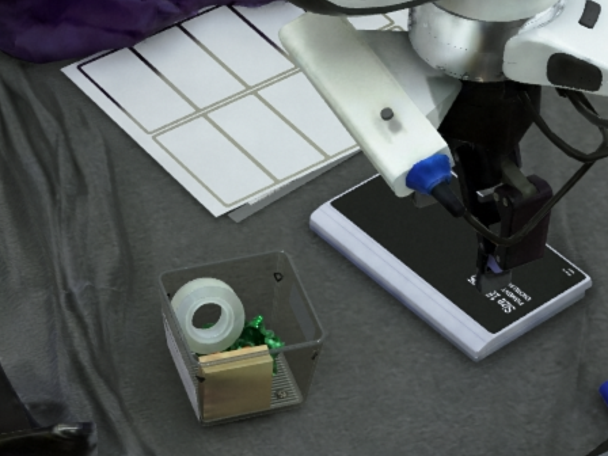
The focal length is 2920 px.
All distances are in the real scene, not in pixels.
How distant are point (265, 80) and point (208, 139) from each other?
0.288ft

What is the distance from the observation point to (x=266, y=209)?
228.1 cm

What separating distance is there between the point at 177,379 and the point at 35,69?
37.1 cm

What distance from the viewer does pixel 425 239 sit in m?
2.237

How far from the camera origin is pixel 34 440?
80.20 inches

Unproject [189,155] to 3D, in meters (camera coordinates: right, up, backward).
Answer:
(-0.091, 0.058, -2.317)

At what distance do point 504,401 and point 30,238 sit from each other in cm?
38.6

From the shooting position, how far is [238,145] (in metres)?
2.328

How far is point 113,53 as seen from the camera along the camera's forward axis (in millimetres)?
2407

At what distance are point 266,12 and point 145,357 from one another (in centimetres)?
41.8

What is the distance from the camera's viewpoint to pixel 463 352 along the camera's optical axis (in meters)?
2.172

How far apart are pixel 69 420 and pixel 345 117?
0.558 metres

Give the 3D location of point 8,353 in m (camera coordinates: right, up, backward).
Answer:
(-0.217, -0.092, -2.145)

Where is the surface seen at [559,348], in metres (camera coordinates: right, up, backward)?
(0.192, -0.090, -2.183)

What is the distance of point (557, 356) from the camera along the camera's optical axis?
7.142 ft

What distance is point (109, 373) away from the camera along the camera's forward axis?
2141 millimetres

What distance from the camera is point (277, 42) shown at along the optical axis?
95.55 inches
